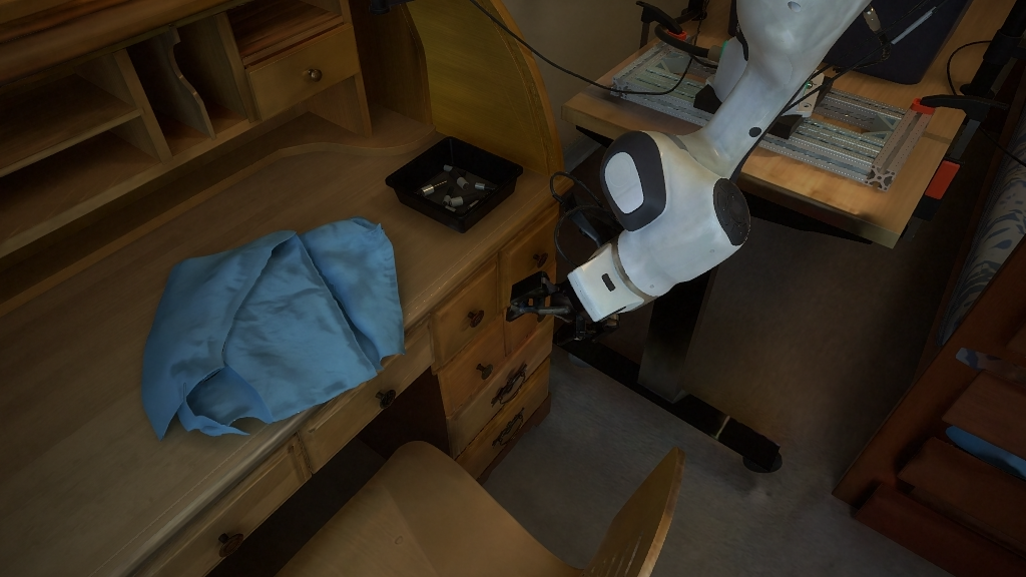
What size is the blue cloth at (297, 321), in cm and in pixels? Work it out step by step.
True span ≈ 34.4 cm
Edge pixels: (142, 370), (397, 291)
Span in the image = √((397 − 142)² + (370 − 291)²) = 267 px
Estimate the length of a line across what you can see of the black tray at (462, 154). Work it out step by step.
True span ≈ 17.3 cm
Edge pixels: (412, 160), (499, 204)
Span in the image = √((499 − 412)² + (204 − 160)²) = 97 px
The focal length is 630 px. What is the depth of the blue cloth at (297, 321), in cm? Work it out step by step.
Depth = focal length × true span ÷ span in the image = 630 × 34.4 ÷ 267 = 81.2 cm
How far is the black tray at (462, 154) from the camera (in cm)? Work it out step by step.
Depth = focal length × true span ÷ span in the image = 630 × 17.3 ÷ 97 = 112.4 cm
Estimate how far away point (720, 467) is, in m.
1.560
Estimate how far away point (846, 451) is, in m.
1.590
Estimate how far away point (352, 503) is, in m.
1.066
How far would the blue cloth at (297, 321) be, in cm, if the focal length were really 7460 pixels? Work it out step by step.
Depth = focal length × true span ÷ span in the image = 7460 × 34.4 ÷ 267 = 961.1 cm
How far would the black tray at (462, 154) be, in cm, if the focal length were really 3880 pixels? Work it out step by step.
Depth = focal length × true span ÷ span in the image = 3880 × 17.3 ÷ 97 = 692.0 cm
